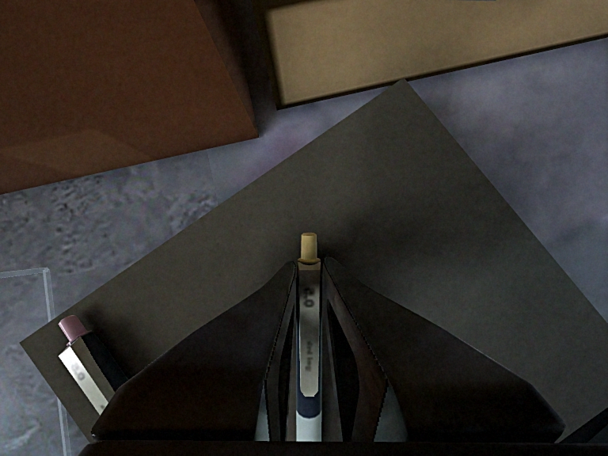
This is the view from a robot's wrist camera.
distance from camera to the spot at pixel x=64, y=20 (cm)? 6cm.
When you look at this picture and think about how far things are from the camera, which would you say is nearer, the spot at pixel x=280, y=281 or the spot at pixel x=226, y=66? The spot at pixel x=280, y=281.
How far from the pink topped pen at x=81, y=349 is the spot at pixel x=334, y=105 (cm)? 18cm.
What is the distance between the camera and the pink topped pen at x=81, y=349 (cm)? 10cm.
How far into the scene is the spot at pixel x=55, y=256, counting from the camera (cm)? 15cm.
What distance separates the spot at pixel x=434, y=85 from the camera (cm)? 16cm.
